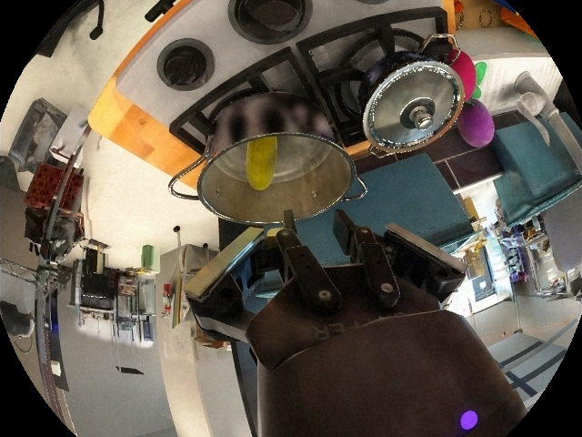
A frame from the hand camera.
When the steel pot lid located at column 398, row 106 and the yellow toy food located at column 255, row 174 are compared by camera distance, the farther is the yellow toy food.
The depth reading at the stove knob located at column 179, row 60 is 11 centimeters.
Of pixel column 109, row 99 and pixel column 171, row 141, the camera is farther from pixel column 171, row 141.
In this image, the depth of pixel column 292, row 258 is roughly 9 centimeters.
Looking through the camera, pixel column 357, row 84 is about 16 centimeters away.
